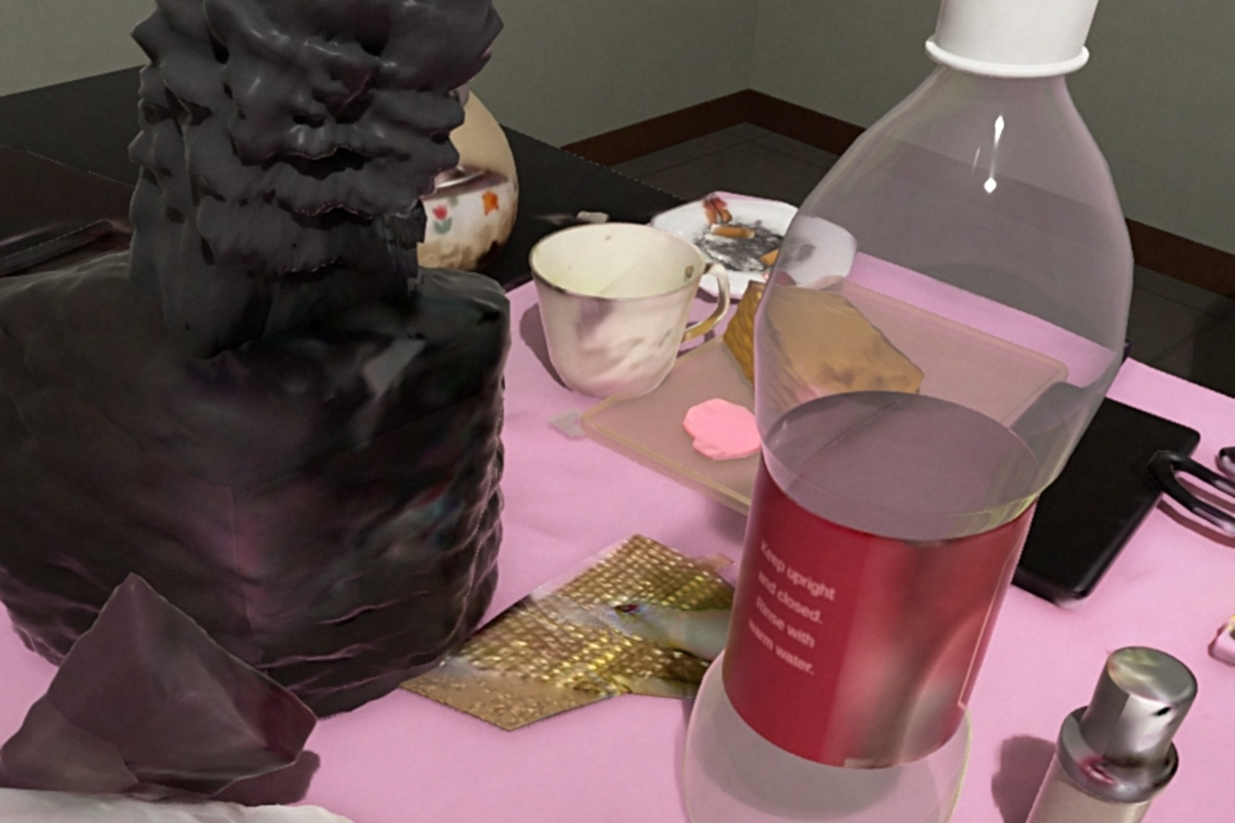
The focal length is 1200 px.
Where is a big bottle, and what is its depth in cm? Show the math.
Location: (868, 575)
Edges: (755, 421), (1030, 524)
Size in the image = √((1030 - 755)² + (524 - 421)²) = 294 px
Physical size ≈ 7.7 cm
Depth = focal length · physical size / size in the image = 1200 · 7.7 / 294 = 31.4 cm
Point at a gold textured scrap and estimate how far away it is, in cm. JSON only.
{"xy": [545, 656], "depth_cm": 48.0}
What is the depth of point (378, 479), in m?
0.397
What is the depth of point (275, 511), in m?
0.377
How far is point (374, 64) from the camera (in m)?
0.317
